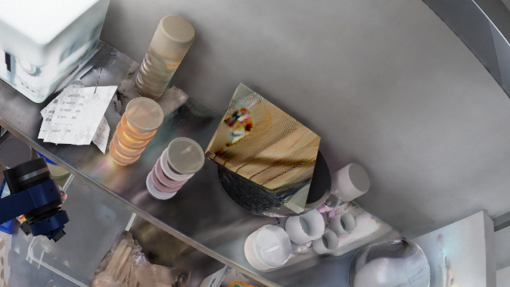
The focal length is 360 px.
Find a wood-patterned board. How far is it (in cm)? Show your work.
Pixel: (258, 137)
Edges: (221, 118), (312, 174)
Size in pixels = √((312 − 221)² + (174 − 118)²) = 107 px
Real size ≈ 20.1 cm
Depth = focal length × real size / size in pixels = 360 × 20.1 / 107 = 67.6 cm
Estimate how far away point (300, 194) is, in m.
0.622
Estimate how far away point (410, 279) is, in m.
0.654
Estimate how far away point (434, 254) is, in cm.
76.9
